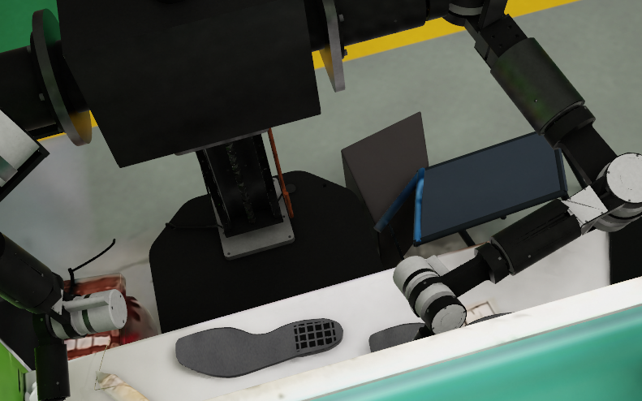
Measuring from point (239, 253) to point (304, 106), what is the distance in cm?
73.2

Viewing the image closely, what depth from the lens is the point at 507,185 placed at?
6.396ft

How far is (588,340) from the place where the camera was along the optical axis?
0.996 metres

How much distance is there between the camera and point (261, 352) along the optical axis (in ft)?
4.481

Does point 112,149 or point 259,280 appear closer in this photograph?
point 112,149

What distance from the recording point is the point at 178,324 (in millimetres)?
1911

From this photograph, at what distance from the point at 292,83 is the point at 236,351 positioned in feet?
1.453

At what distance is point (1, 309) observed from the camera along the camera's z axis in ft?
5.560

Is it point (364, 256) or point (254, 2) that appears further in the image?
point (364, 256)

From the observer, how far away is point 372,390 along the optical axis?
3.247 feet

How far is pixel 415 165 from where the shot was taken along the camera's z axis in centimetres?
213.7

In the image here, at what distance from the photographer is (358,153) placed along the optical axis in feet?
7.142

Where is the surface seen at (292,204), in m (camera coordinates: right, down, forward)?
(-0.069, 0.009, 2.066)

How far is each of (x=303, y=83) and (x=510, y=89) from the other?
0.318 metres

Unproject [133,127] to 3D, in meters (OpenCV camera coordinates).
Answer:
(-0.279, -0.109, 1.261)

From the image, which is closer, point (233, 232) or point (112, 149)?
point (112, 149)

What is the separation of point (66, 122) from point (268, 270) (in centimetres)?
85.6
